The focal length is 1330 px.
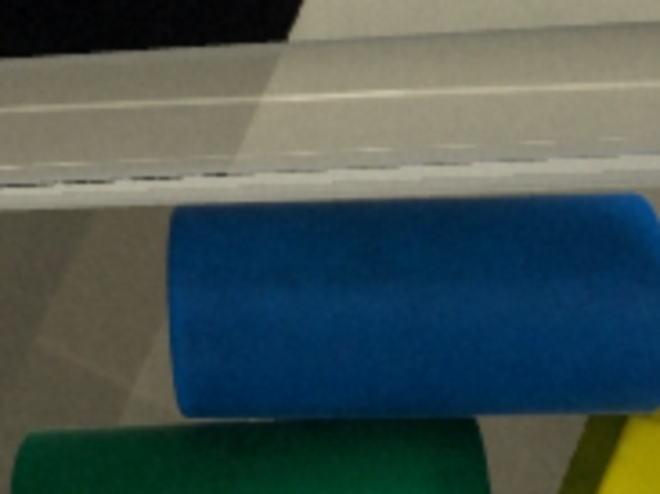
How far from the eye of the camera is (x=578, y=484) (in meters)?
0.190

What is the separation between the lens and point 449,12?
0.191 meters

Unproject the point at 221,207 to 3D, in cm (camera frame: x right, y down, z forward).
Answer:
(-1.4, -0.5, 17.4)

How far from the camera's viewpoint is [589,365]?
6.55 inches

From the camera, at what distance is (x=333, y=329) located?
165 millimetres

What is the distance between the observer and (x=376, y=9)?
0.624 feet

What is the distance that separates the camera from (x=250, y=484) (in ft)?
0.564

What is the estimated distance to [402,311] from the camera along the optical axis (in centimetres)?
16.5

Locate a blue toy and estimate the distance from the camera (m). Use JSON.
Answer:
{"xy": [297, 308], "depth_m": 0.165}

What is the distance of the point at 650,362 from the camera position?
0.166 metres

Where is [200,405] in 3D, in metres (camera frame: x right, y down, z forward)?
(-0.017, 0.020, 0.171)

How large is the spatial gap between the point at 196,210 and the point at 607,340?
0.054m
